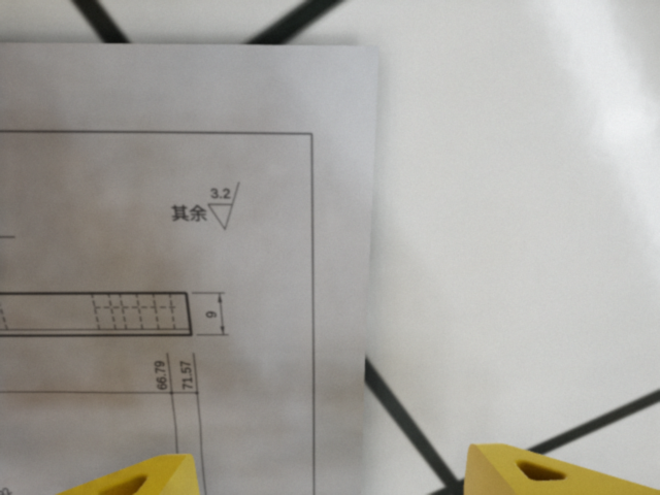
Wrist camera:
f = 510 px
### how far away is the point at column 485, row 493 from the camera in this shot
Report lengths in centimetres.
About 7.9 cm

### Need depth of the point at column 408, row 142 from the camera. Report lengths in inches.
About 3.3 in

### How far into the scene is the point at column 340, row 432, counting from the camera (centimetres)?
About 10.4 cm

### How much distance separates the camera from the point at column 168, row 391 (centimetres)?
About 10.0 cm

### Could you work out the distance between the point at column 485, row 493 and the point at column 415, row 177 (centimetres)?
About 5.2 cm

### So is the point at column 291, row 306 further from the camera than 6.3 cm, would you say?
Yes

